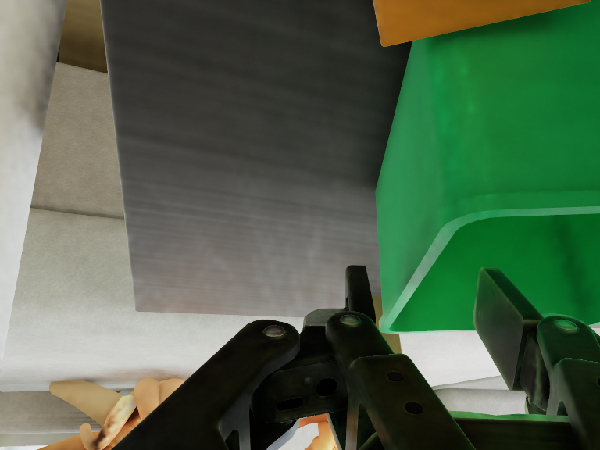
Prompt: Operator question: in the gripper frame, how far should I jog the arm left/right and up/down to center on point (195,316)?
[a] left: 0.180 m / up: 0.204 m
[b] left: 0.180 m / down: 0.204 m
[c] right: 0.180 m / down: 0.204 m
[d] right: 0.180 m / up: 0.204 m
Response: [b] left: 0.180 m / down: 0.204 m

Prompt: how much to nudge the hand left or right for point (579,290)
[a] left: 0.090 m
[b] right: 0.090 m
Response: [b] right: 0.090 m

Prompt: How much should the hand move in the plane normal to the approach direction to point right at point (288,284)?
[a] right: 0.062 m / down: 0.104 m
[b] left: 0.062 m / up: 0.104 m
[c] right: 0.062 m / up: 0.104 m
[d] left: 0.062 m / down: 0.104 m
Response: [d] left: 0.062 m / down: 0.104 m

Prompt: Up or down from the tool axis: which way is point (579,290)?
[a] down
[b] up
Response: [a] down

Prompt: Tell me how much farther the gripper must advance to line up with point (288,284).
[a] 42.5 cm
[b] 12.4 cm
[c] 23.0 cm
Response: [c] 23.0 cm

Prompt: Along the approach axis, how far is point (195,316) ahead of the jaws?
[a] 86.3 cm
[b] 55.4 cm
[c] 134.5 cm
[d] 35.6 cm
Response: [d] 35.6 cm

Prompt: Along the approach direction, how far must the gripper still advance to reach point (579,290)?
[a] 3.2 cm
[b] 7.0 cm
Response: [b] 7.0 cm

